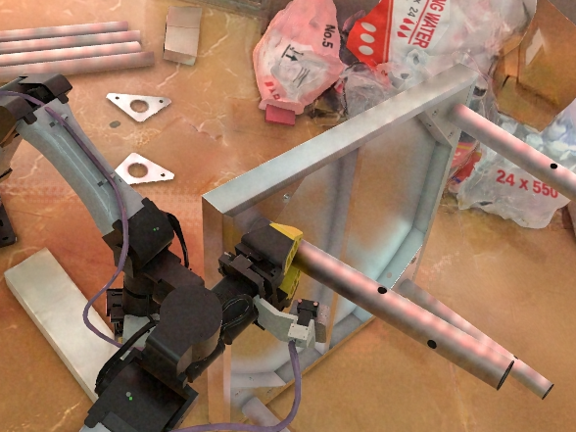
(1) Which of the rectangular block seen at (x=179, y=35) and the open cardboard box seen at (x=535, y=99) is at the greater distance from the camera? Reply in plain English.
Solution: The rectangular block is the more distant one.
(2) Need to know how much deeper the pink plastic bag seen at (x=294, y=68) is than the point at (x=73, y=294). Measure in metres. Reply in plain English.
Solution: About 0.37 m.
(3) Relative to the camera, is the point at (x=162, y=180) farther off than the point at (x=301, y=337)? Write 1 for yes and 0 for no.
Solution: 1
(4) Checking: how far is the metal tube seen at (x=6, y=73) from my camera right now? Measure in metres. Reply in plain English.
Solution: Its depth is about 1.36 m.
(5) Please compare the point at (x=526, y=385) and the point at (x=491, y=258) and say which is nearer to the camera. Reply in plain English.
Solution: The nearer one is the point at (x=526, y=385).
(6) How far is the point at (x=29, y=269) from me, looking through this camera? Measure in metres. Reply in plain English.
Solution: Looks like 1.10 m.
